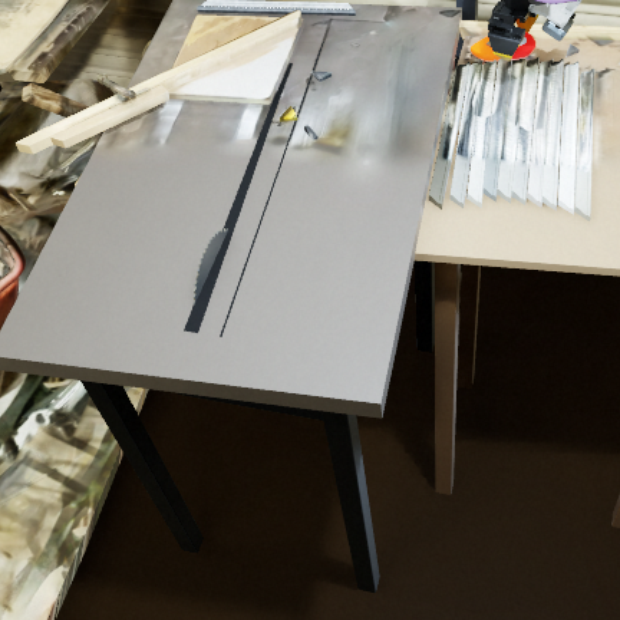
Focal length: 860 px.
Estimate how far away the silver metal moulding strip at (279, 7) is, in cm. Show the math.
Real size ≈ 33.4 cm
Opposite edges: (198, 5), (354, 9)
Apparent size = √((354 - 198)² + (9 - 5)²) = 156 px
Depth = focal length · real size / apparent size = 860 · 33.4 / 156 = 184.1 cm
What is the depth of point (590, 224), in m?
1.412
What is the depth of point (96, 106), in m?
1.599
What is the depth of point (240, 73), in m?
1.654
